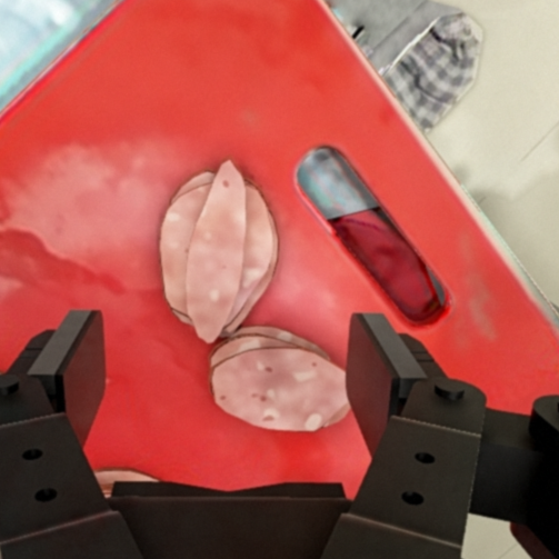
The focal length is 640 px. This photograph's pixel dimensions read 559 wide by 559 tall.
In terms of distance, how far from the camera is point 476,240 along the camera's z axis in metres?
0.265

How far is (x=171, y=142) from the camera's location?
0.243 metres

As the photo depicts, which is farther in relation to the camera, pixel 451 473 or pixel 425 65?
pixel 425 65

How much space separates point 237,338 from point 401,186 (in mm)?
89

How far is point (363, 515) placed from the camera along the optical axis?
0.232 ft

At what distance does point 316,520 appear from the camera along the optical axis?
0.257 ft

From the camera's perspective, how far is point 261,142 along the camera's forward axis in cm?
24.6

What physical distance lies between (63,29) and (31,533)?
0.727ft

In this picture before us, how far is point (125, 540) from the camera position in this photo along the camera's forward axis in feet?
0.200

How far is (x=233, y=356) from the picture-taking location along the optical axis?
0.263m

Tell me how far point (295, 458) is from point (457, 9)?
3.275 feet

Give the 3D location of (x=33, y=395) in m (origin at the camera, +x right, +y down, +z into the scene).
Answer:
(-0.040, 0.019, 0.103)

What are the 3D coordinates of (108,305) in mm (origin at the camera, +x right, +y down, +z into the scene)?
(-71, 11, 260)

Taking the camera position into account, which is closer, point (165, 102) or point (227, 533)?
point (227, 533)

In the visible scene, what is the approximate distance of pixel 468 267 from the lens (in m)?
0.268

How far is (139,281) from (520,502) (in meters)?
0.182
